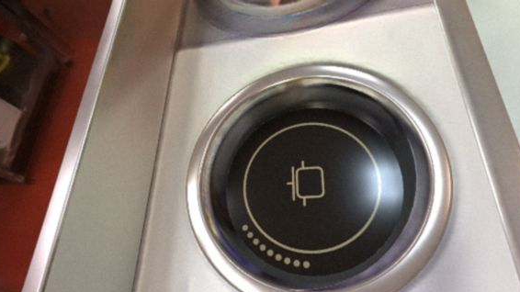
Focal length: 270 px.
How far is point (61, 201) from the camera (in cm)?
18.8
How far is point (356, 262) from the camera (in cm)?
24.5
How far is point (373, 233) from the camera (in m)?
0.251
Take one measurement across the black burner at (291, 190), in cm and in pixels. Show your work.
Physical size ≈ 23.2 cm
Endpoints: (185, 190), (452, 190)
Size in pixels = 452 − 185 = 267 px
